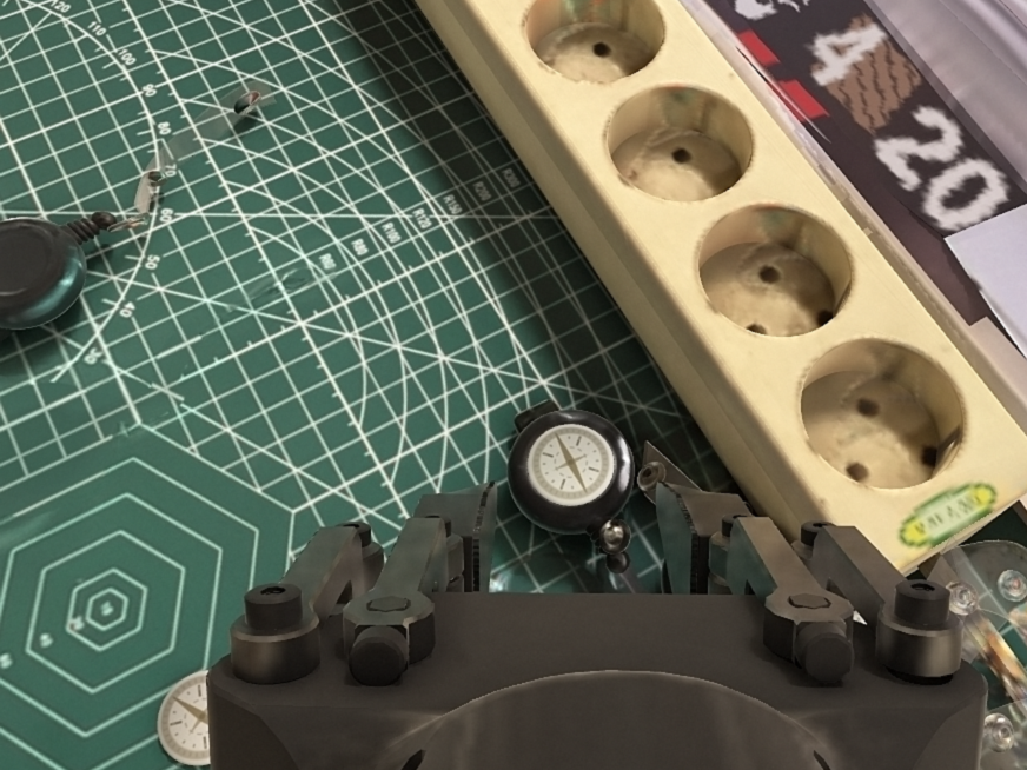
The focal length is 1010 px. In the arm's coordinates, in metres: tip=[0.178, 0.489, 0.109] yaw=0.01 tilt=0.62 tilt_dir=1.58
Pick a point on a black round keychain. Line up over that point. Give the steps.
Black round keychain: at (51, 256)
Spot straight below the gripper: (575, 515)
Offset right in the picture ≈ -0.141 m
Offset up in the picture ≈ 0.073 m
Picture right, in the arm's axes = (cos(yaw), sin(yaw)) = (cos(0.01), sin(0.01)) = (1.000, 0.010)
Picture up, in the arm's axes = (-sin(yaw), cos(yaw)) = (-0.010, 1.000)
Move = offset right * picture right + offset up * picture up = -0.141 * (1.000, 0.010) + 0.073 * (-0.010, 1.000) = (-0.142, 0.072) m
New position = tip + move = (0.178, 0.489) + (-0.142, 0.072) = (0.036, 0.561) m
Length of the move = sqrt((-0.142)^2 + 0.072^2) = 0.159 m
Already lined up (within 0.02 m)? 0.159 >= 0.02, so no
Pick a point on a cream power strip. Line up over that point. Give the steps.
Cream power strip: at (557, 64)
Spot straight below the gripper: (575, 515)
Offset right in the picture ≈ -0.005 m
Offset up in the picture ≈ 0.136 m
Picture right, in the arm's axes = (cos(yaw), sin(yaw)) = (cos(0.01), sin(0.01)) = (1.000, 0.010)
Picture up, in the arm's axes = (-sin(yaw), cos(yaw)) = (-0.010, 1.000)
Move = offset right * picture right + offset up * picture up = -0.005 * (1.000, 0.010) + 0.136 * (-0.010, 1.000) = (-0.006, 0.136) m
New position = tip + move = (0.178, 0.489) + (-0.006, 0.136) = (0.172, 0.625) m
Length of the move = sqrt((-0.006)^2 + 0.136^2) = 0.136 m
Already lined up (within 0.02 m)? 0.136 >= 0.02, so no
